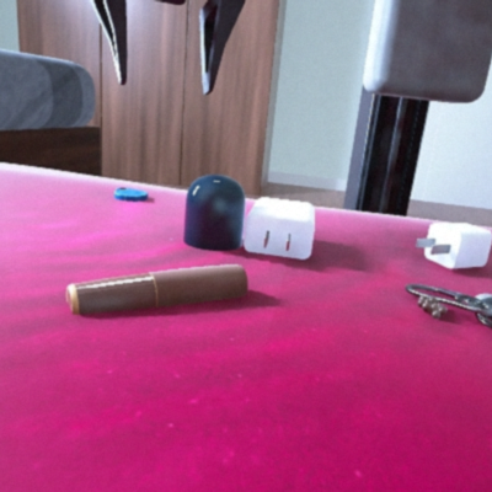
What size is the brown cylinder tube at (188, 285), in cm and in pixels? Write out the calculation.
Real span ≈ 5.1 cm
Opposite edges: (129, 292), (247, 279)
Apparent span = sqrt((247 - 129)^2 + (292 - 279)^2) = 119 px
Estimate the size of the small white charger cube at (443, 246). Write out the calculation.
Real span ≈ 4.8 cm
Opposite edges: (415, 246), (490, 246)
Apparent span = 490 - 415 = 75 px
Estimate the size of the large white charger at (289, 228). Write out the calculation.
Real span ≈ 4.0 cm
Opposite edges: (246, 222), (313, 232)
Apparent span = sqrt((313 - 246)^2 + (232 - 222)^2) = 68 px
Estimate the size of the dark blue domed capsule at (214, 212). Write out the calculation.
Real span ≈ 4.5 cm
Opposite edges: (212, 250), (217, 174)
Apparent span = sqrt((217 - 212)^2 + (250 - 174)^2) = 76 px
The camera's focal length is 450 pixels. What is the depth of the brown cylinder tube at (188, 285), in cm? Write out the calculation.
Distance = focal length * real span / apparent span = 450 * 5.1 / 119 = 19.3 cm
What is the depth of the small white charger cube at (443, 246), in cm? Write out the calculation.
Distance = focal length * real span / apparent span = 450 * 4.8 / 75 = 28.8 cm
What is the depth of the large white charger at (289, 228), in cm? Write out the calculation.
Distance = focal length * real span / apparent span = 450 * 4.0 / 68 = 26.5 cm
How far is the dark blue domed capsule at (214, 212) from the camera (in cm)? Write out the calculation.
Distance = focal length * real span / apparent span = 450 * 4.5 / 76 = 26.6 cm
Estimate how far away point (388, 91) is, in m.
0.658
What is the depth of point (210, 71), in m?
0.331
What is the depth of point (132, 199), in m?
0.364
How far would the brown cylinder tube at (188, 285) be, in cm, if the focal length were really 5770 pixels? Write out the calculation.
Distance = focal length * real span / apparent span = 5770 * 5.1 / 119 = 247.3 cm
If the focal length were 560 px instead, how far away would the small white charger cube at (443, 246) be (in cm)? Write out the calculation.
Distance = focal length * real span / apparent span = 560 * 4.8 / 75 = 35.8 cm
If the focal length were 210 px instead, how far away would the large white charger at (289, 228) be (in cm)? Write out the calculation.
Distance = focal length * real span / apparent span = 210 * 4.0 / 68 = 12.4 cm
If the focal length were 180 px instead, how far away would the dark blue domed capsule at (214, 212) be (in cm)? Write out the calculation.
Distance = focal length * real span / apparent span = 180 * 4.5 / 76 = 10.7 cm
